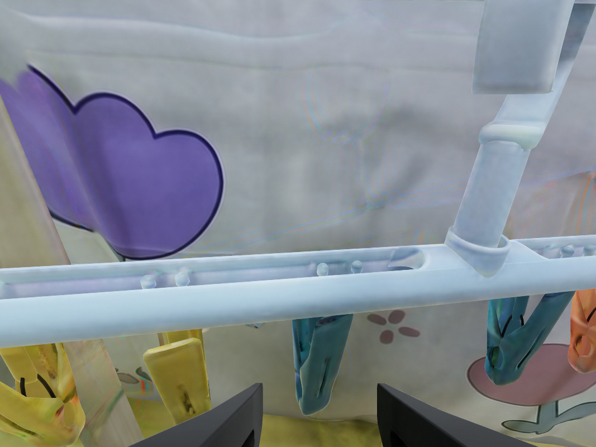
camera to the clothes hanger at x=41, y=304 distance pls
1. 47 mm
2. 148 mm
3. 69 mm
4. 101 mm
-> 3. 69 mm
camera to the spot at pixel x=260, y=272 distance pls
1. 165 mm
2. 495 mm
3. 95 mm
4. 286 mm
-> 3. 95 mm
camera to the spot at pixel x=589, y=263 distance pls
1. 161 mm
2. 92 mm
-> 2. 92 mm
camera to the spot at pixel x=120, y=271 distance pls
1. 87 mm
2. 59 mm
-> 1. 87 mm
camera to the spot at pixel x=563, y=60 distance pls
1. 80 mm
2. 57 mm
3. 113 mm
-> 1. 80 mm
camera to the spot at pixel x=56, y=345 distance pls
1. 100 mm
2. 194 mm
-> 1. 100 mm
